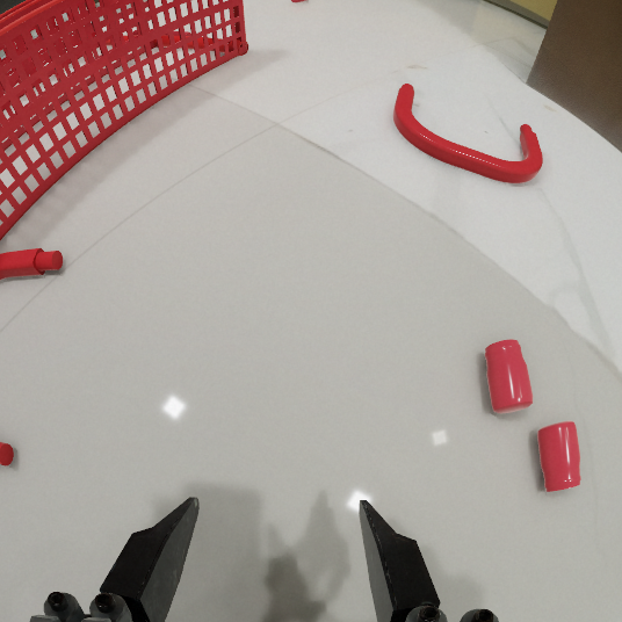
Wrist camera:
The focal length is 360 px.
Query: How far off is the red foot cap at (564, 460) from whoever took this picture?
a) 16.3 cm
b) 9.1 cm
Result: a) 16.3 cm
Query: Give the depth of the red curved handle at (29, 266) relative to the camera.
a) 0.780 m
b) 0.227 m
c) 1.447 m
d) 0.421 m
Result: b) 0.227 m
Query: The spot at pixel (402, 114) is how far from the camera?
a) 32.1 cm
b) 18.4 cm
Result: a) 32.1 cm
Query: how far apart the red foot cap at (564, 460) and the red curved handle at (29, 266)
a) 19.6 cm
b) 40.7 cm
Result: b) 40.7 cm
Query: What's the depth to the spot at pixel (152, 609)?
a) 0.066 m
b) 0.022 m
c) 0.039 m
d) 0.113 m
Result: a) 0.066 m
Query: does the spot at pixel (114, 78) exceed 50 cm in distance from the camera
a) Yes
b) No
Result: b) No
